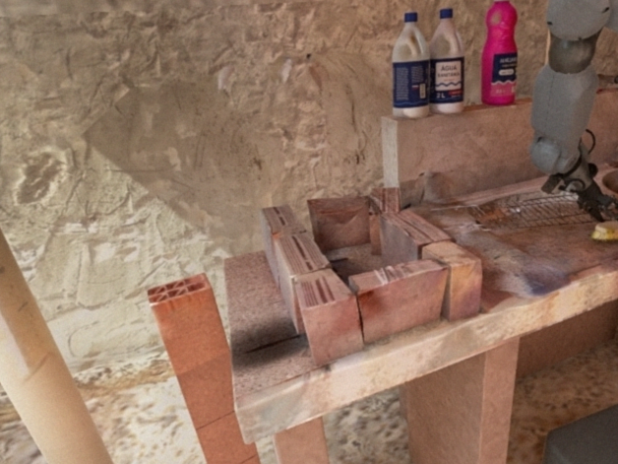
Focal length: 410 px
The brick seen at (379,302) and the yellow scrubbing brush seen at (612,232): which of them is farther from the lens?
Answer:
The yellow scrubbing brush.
What's the range from the camera to the pink bottle seen at (495,75), in mm?
Answer:
Depth: 1282 mm.
Not the length, the width: how wide is the pink bottle seen at (495,75), in mm?
Answer:
Best guess: 104 mm.
